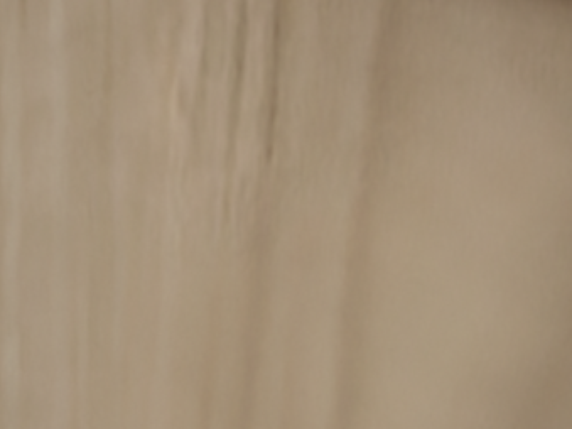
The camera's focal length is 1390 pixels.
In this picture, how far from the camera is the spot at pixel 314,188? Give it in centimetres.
22.2
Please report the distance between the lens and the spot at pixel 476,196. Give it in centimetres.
21.4
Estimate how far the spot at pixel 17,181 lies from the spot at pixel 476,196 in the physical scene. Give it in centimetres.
7.7
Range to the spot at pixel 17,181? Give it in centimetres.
23.8
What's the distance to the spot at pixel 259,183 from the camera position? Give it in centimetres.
22.5
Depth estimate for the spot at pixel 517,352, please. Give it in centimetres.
21.5
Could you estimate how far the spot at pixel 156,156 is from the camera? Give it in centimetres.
23.0
